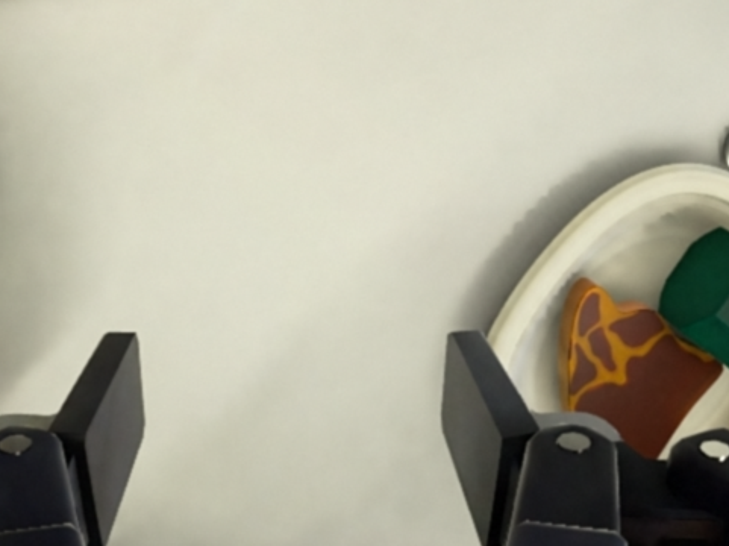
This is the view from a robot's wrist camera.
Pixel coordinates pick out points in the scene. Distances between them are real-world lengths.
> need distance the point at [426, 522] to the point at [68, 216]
0.189m
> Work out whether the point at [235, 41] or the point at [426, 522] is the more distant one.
the point at [426, 522]
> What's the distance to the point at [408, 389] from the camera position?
0.264m
